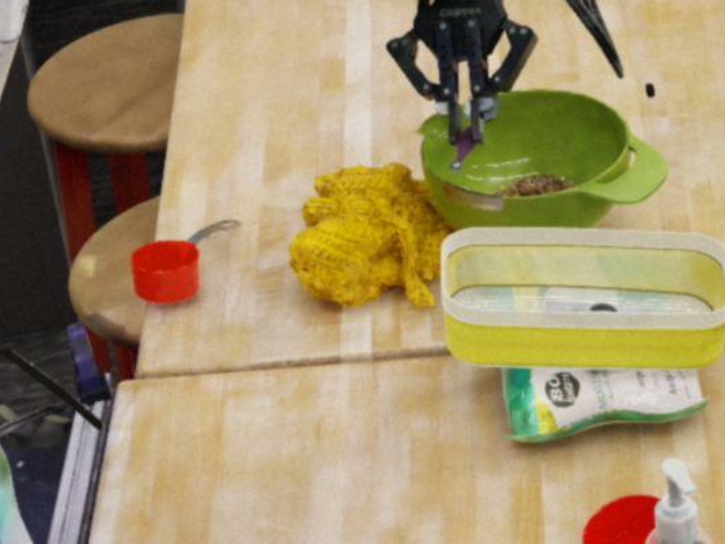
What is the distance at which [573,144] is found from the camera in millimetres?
2350

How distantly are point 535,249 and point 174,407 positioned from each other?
33.5 cm

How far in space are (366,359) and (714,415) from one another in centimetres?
31.4

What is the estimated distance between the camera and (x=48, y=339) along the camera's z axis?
13.128 ft

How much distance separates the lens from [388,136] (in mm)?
2482

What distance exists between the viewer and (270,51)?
2.655 metres

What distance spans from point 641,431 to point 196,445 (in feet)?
1.204

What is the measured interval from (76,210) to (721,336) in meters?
1.428

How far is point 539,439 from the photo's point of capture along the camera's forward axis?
80.08 inches

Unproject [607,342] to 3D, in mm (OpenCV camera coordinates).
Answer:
(195, 56, 2016)

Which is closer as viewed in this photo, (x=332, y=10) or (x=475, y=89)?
(x=475, y=89)

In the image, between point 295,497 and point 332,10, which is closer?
point 295,497

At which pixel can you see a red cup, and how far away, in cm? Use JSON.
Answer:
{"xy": [158, 276], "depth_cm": 225.7}

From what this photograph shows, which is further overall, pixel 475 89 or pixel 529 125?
pixel 529 125

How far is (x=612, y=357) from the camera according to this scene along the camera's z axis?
202.6 cm

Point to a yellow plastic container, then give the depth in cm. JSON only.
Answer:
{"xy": [690, 302], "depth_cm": 211.3}

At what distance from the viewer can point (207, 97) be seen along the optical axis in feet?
8.495

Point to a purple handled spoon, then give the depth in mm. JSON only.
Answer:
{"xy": [454, 166], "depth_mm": 2138}

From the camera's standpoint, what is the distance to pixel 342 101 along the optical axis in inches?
100.40

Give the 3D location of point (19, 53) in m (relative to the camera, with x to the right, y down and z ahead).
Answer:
(-0.508, -0.324, 3.759)
